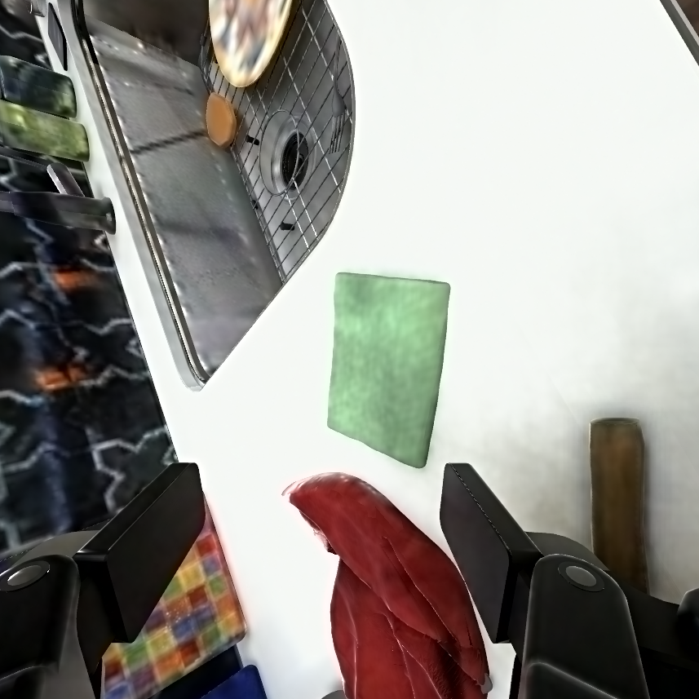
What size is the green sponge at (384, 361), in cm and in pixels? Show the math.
True size ≈ 10.1 cm
Opposite edges: (376, 450), (393, 277)
Size in pixels = √((393 − 376)² + (450 − 277)²) = 174 px
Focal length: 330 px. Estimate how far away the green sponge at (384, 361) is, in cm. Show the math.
Distance = focal length × true size / size in pixels = 330 × 10.1 / 174 = 19.2 cm
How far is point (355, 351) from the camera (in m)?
0.200
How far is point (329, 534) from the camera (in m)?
0.245
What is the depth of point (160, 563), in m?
0.075
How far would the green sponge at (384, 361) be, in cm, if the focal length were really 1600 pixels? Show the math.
Distance = focal length × true size / size in pixels = 1600 × 10.1 / 174 = 92.9 cm
